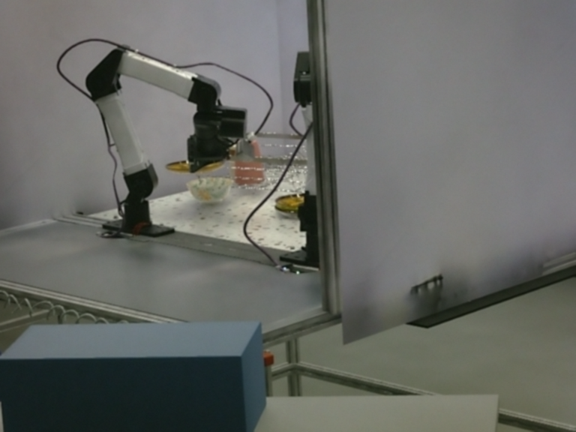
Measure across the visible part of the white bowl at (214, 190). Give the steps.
Real span ≈ 9.8 cm
Opposite edges: (189, 191), (228, 191)
Span in the image = 228 − 189 = 39 px
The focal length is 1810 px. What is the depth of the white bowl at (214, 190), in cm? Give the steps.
Distance = focal length × real span ÷ span in the image = 1810 × 9.8 ÷ 39 = 454.8 cm
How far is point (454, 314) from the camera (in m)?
3.749
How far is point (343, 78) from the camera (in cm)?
347.3
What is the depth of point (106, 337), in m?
2.537
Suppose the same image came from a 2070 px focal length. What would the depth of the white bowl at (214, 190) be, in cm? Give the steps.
Distance = focal length × real span ÷ span in the image = 2070 × 9.8 ÷ 39 = 520.2 cm
